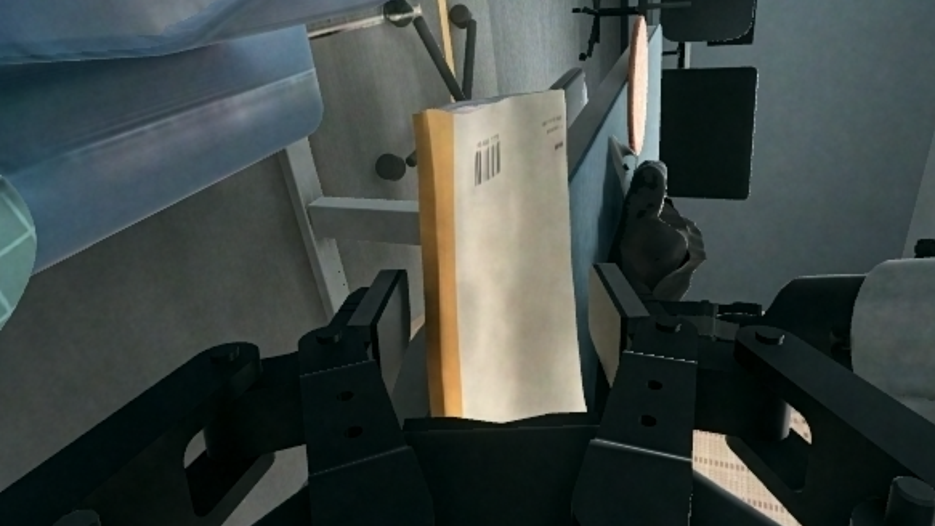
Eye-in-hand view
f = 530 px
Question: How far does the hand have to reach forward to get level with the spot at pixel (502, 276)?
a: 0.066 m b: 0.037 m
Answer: b: 0.037 m

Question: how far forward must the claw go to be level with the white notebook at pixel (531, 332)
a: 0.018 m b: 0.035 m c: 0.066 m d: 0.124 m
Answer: c: 0.066 m

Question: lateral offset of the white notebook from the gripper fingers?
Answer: Right 0.014 m.

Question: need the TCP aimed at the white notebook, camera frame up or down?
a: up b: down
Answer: b: down

